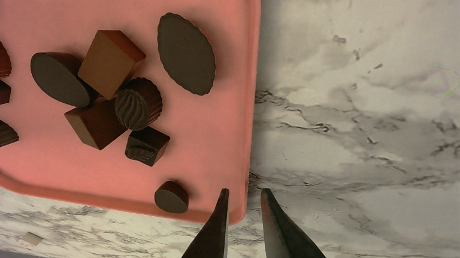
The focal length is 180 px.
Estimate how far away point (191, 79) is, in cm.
9.5
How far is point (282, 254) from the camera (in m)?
0.083
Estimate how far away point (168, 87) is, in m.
0.118
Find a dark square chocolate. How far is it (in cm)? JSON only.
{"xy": [143, 147], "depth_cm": 13.0}
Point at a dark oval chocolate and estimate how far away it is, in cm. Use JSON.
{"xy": [57, 70], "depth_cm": 10.6}
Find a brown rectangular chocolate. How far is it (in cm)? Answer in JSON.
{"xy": [111, 64], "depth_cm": 10.0}
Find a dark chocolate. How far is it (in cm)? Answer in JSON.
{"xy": [182, 37], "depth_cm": 8.5}
